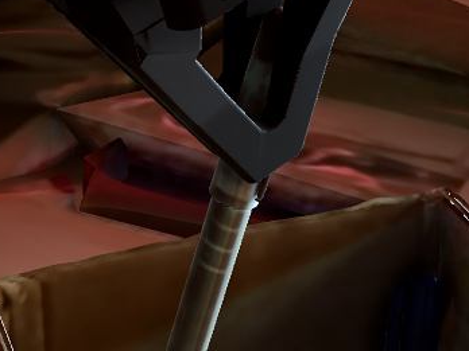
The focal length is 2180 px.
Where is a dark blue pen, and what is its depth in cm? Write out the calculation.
Location: (417, 330)
Edges: (388, 310), (440, 315)
Apparent size = sqrt((440 - 388)^2 + (315 - 310)^2) = 52 px
True size: about 1.3 cm
Distance from the camera = focal length * true size / apparent size = 2180 * 1.3 / 52 = 54.5 cm
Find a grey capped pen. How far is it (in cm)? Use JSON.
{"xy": [190, 320], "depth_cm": 48.5}
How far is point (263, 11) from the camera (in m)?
0.46
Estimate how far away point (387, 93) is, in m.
0.91
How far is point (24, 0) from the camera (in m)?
0.97
